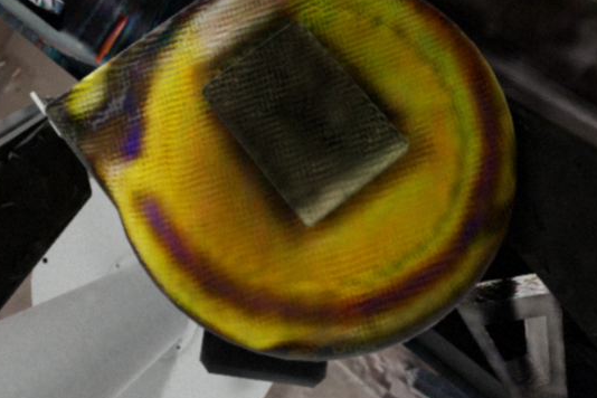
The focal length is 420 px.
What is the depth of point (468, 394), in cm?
10.6
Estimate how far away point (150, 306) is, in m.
0.613
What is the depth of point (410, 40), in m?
0.071
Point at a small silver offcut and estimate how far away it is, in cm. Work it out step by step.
Position in the image: (533, 384)
Edge pixels: (488, 362), (562, 319)
Span in the image = √((562 - 488)² + (362 - 319)²) = 86 px
Real span ≈ 2.1 cm
Distance = focal length · real span / span in the image = 420 · 2.1 / 86 = 10.3 cm
